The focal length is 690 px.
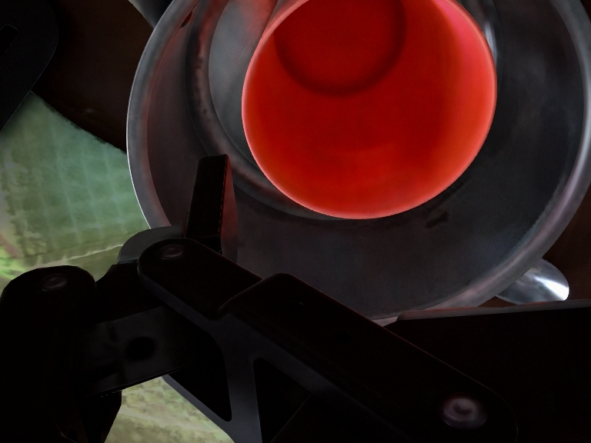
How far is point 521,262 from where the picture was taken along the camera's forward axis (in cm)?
25.0

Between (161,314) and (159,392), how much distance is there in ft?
0.84

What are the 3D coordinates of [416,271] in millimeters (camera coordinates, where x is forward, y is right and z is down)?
(279, 49, 20)

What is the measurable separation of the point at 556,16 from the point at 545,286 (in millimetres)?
169

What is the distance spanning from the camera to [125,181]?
301 millimetres

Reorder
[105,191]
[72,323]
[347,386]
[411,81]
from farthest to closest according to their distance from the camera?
1. [105,191]
2. [411,81]
3. [72,323]
4. [347,386]

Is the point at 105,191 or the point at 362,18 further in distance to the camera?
the point at 105,191

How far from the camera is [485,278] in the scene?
0.26m

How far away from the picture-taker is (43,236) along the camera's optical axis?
28.5 centimetres

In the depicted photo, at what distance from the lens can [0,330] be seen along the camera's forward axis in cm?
10.0

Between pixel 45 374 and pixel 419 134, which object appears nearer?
pixel 45 374

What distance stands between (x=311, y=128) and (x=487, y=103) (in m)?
0.07

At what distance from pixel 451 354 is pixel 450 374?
0.041 ft

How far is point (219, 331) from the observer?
0.10 m

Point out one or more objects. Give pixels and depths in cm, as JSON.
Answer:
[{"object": "red cup", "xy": [377, 97], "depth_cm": 27.9}]

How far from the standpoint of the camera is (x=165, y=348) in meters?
0.12

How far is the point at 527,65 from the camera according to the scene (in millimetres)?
259

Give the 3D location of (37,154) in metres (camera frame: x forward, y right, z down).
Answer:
(0.276, -0.103, -0.027)
